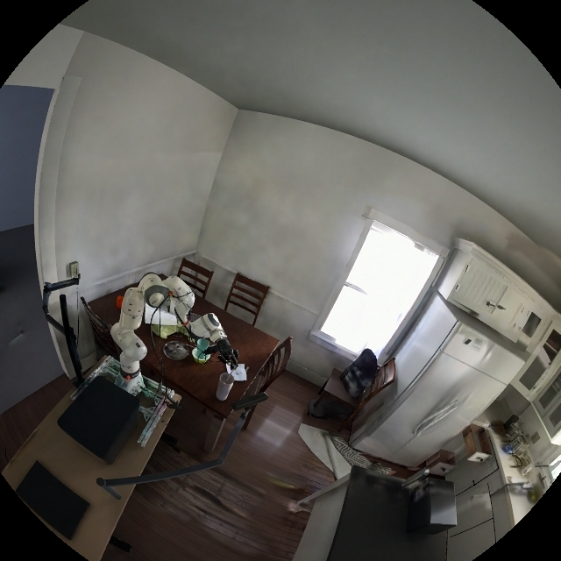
* **farther of the point at (57,227) and the rucksack @ (362,366):** the rucksack @ (362,366)
* **farther of the tall cup @ (228,385) and the point at (331,477):** the point at (331,477)
* **farther of the point at (401,433) and the chair @ (206,273):** the chair @ (206,273)
